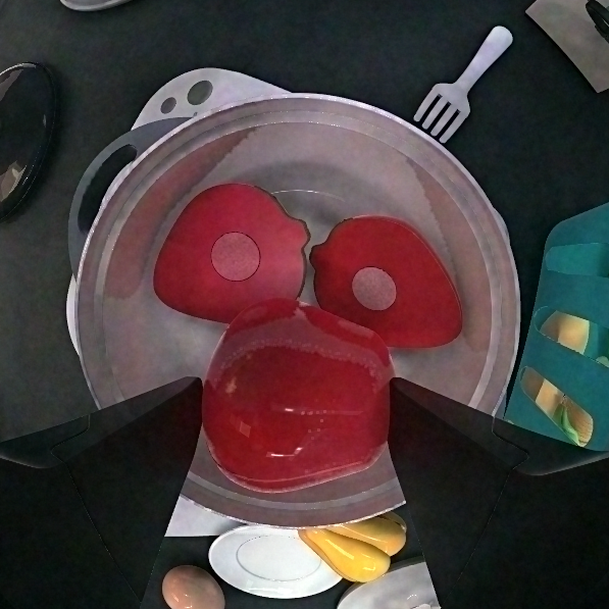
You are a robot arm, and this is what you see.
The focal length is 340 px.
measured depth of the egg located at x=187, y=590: 16.9 centimeters
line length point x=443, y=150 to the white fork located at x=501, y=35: 16.3 centimeters
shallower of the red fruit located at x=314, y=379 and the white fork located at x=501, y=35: The red fruit
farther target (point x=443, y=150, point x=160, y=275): Point x=160, y=275
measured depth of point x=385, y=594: 19.9 centimeters
